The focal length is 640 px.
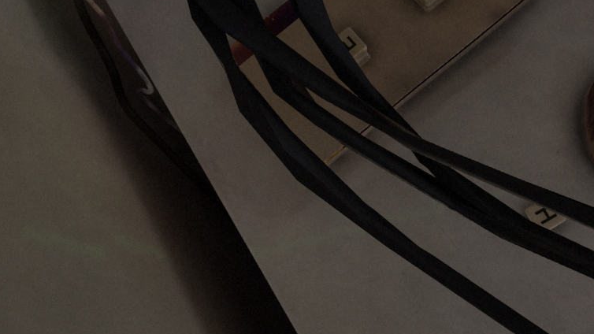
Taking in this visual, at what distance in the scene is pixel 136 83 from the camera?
2.174ft

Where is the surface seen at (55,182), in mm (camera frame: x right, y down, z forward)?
(-129, 9, 364)

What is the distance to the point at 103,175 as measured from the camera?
43.6 centimetres

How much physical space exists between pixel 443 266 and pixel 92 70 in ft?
1.460

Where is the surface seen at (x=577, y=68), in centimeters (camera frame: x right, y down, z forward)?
(18.9, -6.7, 41.6)

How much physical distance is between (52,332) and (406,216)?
22.6 cm

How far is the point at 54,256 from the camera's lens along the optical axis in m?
0.317

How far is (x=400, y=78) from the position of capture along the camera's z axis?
1.345 ft

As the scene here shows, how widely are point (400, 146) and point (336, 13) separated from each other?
9.8cm

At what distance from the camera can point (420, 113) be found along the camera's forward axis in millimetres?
432

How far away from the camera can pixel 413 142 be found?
133mm

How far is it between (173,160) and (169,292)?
0.432 ft

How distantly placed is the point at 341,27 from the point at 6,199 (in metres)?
0.228

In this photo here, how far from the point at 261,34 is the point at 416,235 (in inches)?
12.12

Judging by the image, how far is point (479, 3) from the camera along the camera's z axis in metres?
0.411

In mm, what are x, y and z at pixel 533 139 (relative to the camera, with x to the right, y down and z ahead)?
(157, -18, 411)

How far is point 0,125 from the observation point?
34.4 centimetres

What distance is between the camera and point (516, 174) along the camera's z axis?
408 millimetres
